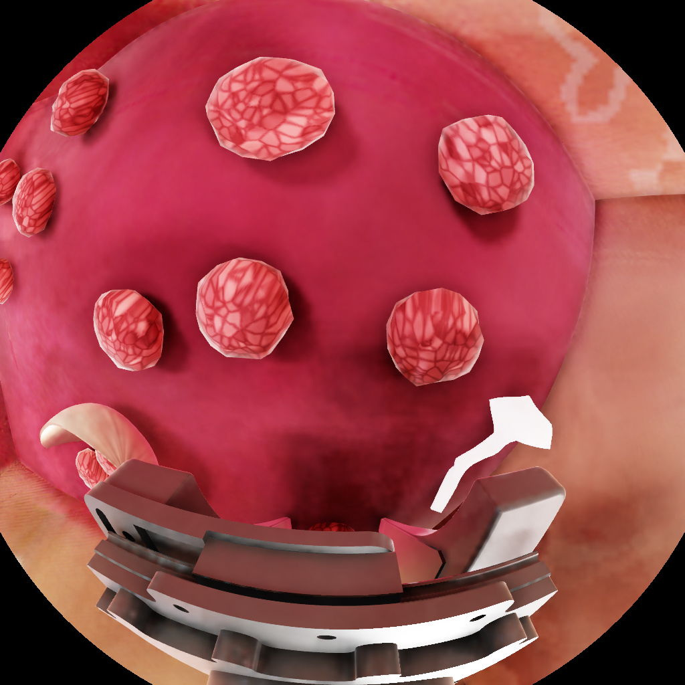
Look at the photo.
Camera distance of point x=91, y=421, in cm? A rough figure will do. Roughly 7 cm
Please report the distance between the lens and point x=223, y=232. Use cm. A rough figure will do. Roughly 7 cm
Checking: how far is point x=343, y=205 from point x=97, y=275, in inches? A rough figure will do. Roughly 4 in
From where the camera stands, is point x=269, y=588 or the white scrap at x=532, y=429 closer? Point x=269, y=588
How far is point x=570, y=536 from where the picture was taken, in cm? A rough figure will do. Roughly 6 cm
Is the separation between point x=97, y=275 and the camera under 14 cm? Yes
